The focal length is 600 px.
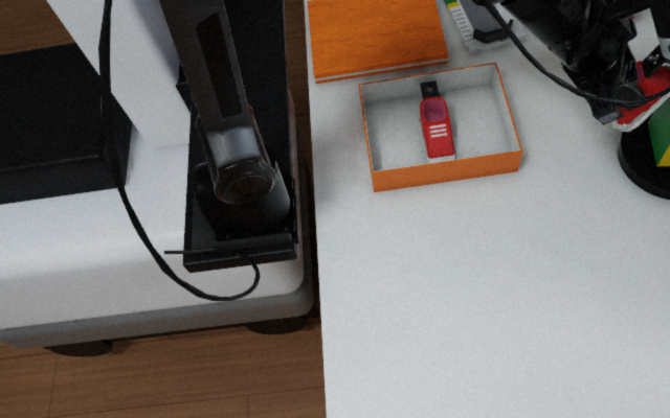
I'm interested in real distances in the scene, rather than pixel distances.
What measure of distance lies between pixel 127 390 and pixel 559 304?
1155mm

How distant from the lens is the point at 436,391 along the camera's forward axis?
0.651 metres

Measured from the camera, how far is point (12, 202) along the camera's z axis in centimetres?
100.3

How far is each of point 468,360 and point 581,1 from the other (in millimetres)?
382

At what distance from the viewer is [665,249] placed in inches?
27.28

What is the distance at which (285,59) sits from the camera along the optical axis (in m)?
0.855

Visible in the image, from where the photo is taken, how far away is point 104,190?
999 millimetres

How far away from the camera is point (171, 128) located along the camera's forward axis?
0.973 m

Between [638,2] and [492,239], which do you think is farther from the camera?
[492,239]

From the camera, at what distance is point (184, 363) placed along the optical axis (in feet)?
4.882

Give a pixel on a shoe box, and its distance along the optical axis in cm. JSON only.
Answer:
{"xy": [388, 119], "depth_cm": 82.9}

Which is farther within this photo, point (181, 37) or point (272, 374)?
point (272, 374)

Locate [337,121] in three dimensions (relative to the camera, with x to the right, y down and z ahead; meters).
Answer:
(0.004, -0.123, 0.845)

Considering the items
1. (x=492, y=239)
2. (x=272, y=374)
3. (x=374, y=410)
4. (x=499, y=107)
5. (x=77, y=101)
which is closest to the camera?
(x=374, y=410)

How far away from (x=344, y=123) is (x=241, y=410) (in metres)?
0.858

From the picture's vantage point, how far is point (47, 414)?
4.830 ft

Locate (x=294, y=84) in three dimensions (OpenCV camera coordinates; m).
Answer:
(-0.126, -0.392, 1.879)

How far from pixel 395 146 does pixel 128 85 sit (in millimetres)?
403
